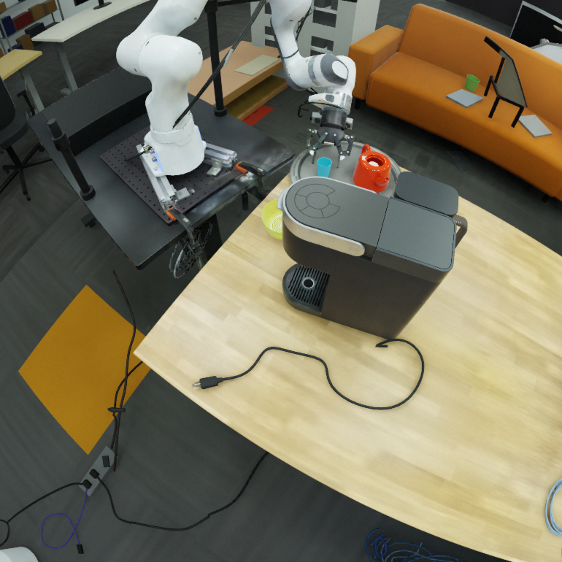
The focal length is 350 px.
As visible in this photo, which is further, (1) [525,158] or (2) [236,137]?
(1) [525,158]

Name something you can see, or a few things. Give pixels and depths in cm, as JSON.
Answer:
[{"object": "red teapot", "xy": [369, 174], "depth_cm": 91.1}, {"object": "water tank lid", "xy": [448, 198], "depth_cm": 55.6}, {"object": "black coffee maker", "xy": [347, 260], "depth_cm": 55.4}, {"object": "black power cord", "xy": [205, 385], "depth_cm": 68.6}]

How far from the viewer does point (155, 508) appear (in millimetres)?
1152

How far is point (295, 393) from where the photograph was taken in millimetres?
695

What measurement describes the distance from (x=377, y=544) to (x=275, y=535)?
41.4 cm

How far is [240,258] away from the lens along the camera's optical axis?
0.858 meters

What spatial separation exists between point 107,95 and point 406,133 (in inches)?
79.73

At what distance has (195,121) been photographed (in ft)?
3.722

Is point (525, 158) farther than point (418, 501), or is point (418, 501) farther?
point (525, 158)

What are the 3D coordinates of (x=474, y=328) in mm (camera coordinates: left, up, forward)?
(-477, -122, 757)

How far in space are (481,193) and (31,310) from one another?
2871 millimetres

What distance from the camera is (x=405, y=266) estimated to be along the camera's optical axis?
0.507 meters

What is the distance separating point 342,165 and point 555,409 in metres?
0.937

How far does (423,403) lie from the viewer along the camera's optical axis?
675mm

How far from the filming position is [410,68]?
2000mm

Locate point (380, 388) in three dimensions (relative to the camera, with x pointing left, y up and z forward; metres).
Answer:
(-0.211, -0.233, 0.696)

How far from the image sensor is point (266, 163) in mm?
1017

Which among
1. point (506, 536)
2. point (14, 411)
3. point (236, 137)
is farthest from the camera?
point (14, 411)
